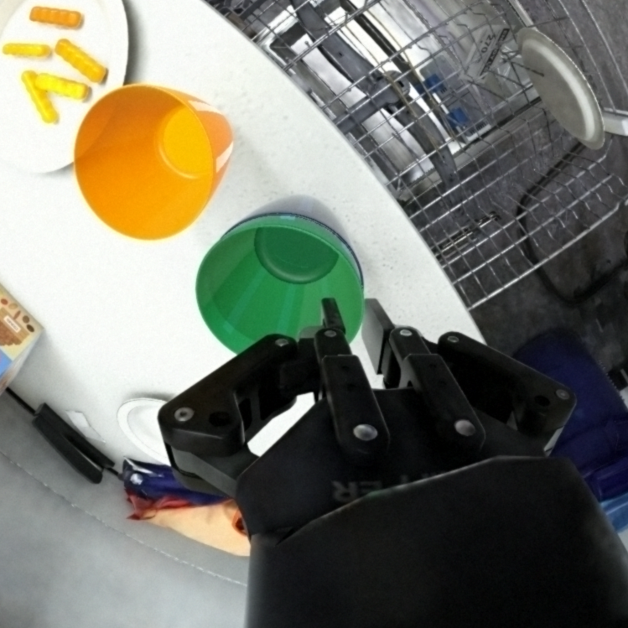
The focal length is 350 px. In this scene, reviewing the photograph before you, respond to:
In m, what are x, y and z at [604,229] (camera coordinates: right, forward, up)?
(1.165, 1.013, 0.320)

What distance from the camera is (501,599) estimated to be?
0.024m

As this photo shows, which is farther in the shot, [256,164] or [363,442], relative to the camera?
[256,164]

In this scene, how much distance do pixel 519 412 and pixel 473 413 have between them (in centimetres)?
2.8

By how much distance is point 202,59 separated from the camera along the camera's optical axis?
0.540 ft

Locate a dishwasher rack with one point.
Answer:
(378,86)

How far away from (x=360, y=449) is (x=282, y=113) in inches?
7.55

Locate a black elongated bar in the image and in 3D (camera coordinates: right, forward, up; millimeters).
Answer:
(54,428), at (-405, 416, -186)

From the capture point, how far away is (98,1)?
0.418 feet

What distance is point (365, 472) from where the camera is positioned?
0.072 m

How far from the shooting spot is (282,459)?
75 mm

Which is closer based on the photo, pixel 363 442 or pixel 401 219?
pixel 363 442

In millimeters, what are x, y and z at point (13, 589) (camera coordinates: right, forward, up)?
(-441, 260, -438)

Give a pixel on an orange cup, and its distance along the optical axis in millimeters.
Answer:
[165,164], 197 millimeters

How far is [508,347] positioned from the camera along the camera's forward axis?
4.527 ft

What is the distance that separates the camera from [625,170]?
865mm

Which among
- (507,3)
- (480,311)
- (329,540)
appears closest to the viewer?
(329,540)

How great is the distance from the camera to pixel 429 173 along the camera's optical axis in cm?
79.7

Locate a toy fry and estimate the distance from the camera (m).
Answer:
[78,91], 0.162 m

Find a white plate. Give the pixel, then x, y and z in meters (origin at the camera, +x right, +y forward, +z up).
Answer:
[563, 96], at (0.313, 0.285, 0.256)

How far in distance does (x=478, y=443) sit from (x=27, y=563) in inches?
25.60

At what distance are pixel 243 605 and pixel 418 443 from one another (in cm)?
81.2
